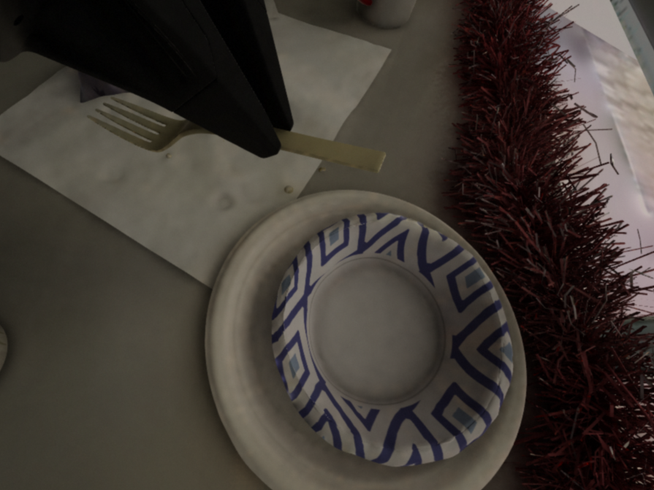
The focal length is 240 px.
<question>How far off is the red tinsel garland from whoever took this picture?</question>
<answer>17.0 cm</answer>
<question>depth from camera for the paper bowl</question>
<answer>17.6 cm</answer>
<question>will need to grip the paper bowl, how wide is it</question>
<answer>14.5 cm</answer>
<question>Please tell me the depth of the fork at column 175, row 134 as seen from the camera.</question>
<answer>12.5 cm</answer>
